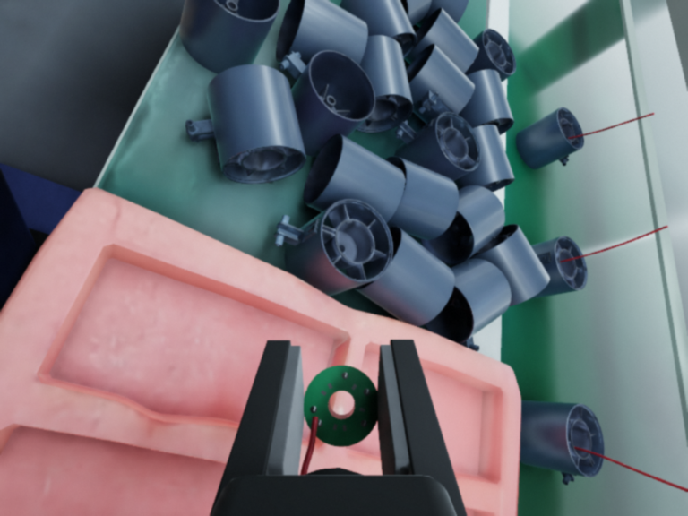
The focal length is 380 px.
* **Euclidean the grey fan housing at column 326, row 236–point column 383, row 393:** 14.4 cm.
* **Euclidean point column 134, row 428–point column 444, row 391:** 20.8 cm.
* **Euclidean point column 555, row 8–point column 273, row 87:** 68.3 cm.
